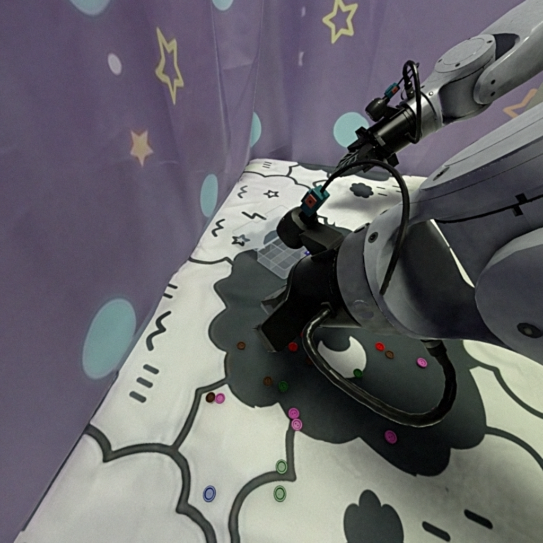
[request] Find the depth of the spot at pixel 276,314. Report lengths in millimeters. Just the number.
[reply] 206
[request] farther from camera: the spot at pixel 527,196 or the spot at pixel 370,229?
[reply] spot at pixel 370,229
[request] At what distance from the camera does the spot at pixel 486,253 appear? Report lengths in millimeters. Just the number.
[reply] 97
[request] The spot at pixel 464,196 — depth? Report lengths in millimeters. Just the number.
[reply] 91
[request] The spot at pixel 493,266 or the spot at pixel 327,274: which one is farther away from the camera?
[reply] spot at pixel 327,274
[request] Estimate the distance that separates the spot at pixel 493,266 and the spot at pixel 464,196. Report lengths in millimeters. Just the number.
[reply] 26
